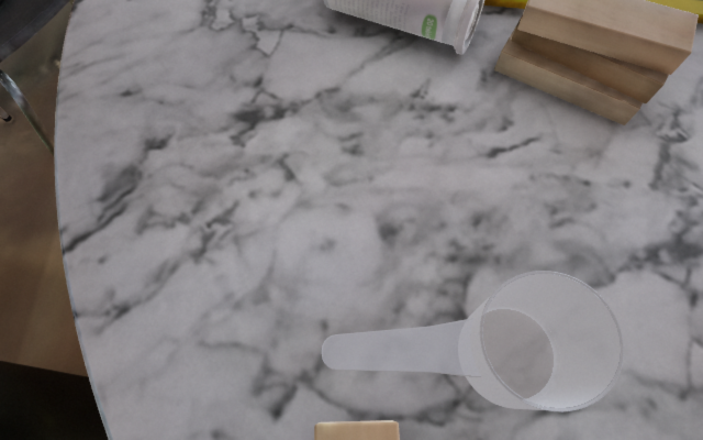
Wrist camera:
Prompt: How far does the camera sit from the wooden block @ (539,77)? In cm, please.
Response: Roughly 24.3 cm from the viewpoint.

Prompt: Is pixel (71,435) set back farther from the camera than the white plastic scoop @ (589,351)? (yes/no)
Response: yes

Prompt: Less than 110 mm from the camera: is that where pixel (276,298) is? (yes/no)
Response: no

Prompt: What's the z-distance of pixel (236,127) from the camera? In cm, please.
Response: 24.5 cm.

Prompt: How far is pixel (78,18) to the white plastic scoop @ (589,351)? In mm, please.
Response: It comes to 327 mm.

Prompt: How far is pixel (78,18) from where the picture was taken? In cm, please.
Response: Pixel (78,18) sits about 27.7 cm away.

